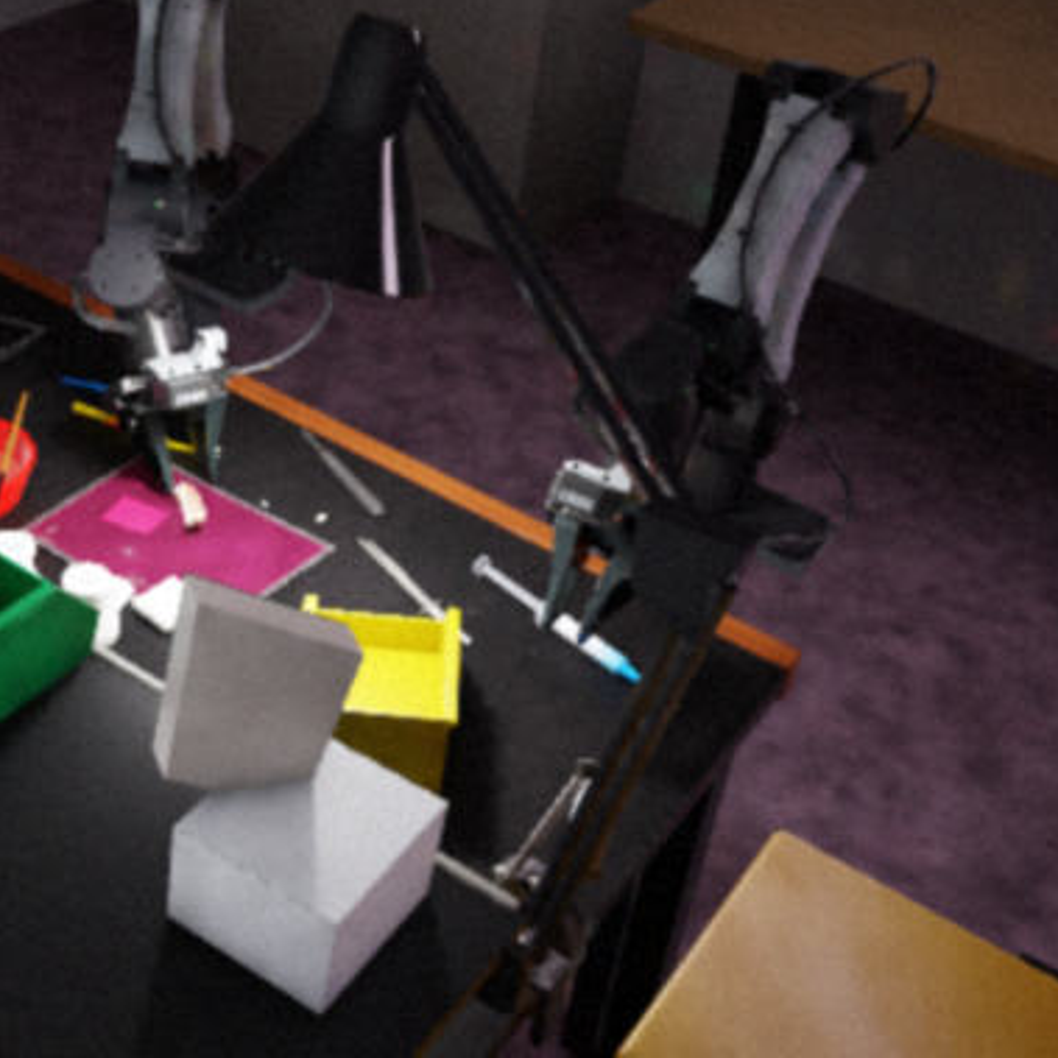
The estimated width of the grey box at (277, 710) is 9.2 cm.
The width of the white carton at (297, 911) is 12.6 cm.
